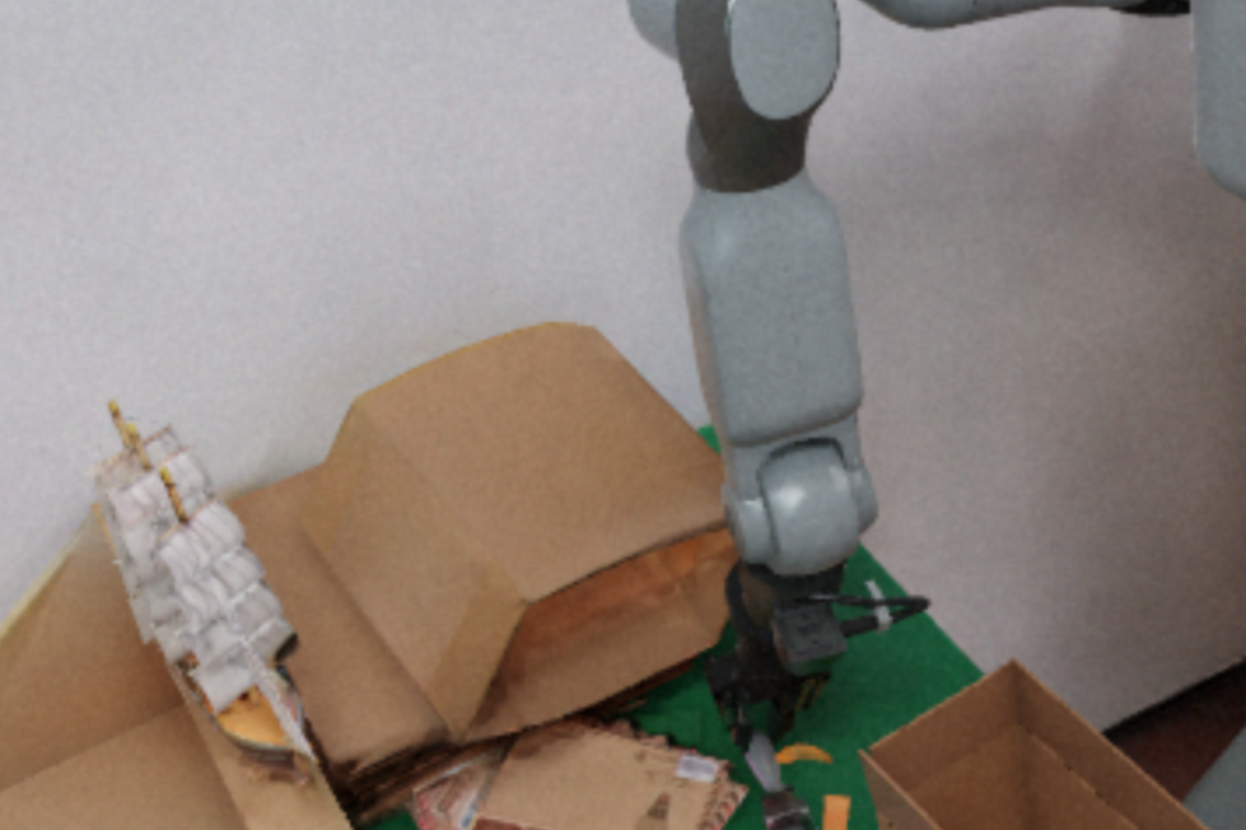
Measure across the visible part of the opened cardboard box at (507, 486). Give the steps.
Real size ≈ 30.8 cm
Edge pixels: (441, 354), (612, 696)
Apparent size = sqrt((612 - 441)^2 + (696 - 354)^2) = 382 px
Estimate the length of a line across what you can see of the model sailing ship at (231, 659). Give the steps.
Real size ≈ 25.3 cm
Edge pixels: (122, 447), (294, 780)
Apparent size = sqrt((294 - 122)^2 + (780 - 447)^2) = 375 px
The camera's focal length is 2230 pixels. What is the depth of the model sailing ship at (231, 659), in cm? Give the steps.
Depth = focal length * real size / apparent size = 2230 * 25.3 / 375 = 150.5 cm
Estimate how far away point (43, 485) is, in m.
1.799
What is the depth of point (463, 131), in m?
1.812
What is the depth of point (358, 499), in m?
1.746
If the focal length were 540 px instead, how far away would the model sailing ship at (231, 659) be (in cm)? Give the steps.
Depth = focal length * real size / apparent size = 540 * 25.3 / 375 = 36.4 cm
